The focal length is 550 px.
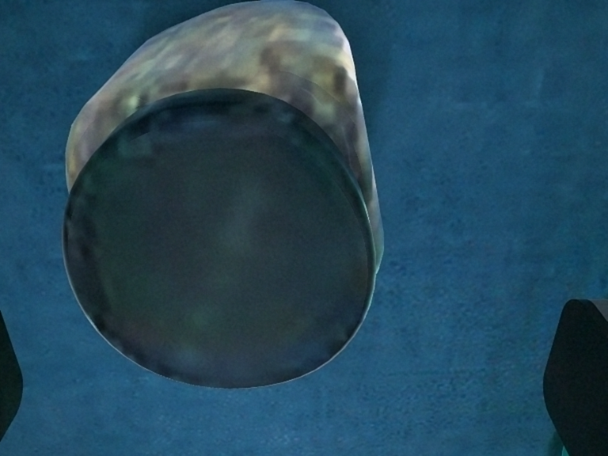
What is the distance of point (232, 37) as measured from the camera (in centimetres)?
13.5

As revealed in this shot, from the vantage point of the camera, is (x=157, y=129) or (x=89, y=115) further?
(x=89, y=115)

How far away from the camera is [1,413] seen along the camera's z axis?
84 mm

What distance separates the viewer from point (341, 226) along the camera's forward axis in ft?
0.35

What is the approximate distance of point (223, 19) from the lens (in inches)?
6.11

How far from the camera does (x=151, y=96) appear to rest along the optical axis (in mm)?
115

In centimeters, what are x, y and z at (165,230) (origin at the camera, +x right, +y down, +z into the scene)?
(-2.7, 0.1, 10.8)

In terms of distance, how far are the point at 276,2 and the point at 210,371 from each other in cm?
10.5

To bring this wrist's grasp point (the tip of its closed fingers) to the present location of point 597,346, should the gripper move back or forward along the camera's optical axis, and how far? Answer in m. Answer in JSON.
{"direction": "back", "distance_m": 0.018}

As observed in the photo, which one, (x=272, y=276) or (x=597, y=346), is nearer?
(x=597, y=346)

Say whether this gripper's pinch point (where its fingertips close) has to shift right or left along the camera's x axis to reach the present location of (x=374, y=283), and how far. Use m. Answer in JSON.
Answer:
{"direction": "right", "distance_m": 0.018}

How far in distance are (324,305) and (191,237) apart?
0.102ft

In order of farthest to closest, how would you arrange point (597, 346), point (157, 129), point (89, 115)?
point (89, 115) > point (157, 129) > point (597, 346)

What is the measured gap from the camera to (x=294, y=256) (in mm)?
111

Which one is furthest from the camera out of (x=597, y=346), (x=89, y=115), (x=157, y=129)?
(x=89, y=115)

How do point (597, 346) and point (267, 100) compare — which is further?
point (267, 100)

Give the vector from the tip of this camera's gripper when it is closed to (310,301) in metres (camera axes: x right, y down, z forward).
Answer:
(0.005, 0.000, 0.025)

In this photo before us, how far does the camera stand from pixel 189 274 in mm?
112

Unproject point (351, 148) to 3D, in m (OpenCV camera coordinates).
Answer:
(0.010, -0.017, 0.120)

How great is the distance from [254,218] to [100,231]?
0.100 feet

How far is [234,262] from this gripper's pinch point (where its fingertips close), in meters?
0.02

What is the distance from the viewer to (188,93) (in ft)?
0.35

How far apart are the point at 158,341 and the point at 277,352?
2.6 cm

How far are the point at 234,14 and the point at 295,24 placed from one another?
0.091ft

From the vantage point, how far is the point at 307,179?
0.10 meters

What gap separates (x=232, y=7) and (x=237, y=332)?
0.10 metres

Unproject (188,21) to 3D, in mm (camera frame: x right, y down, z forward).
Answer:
(-35, -62, 166)
